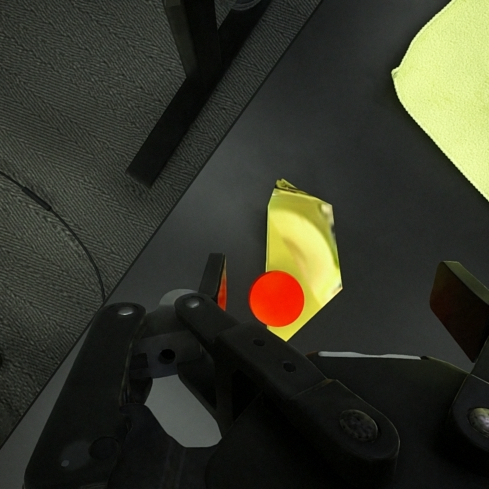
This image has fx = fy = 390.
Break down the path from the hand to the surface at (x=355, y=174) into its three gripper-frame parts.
Right by 0.049 m, up by 0.006 m and forward by 0.147 m
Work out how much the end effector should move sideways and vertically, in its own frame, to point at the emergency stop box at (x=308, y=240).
Right by 0.003 m and down by 0.019 m
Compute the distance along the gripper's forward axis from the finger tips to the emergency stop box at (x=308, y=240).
0.069 m
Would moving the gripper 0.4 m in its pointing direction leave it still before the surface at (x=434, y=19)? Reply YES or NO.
NO
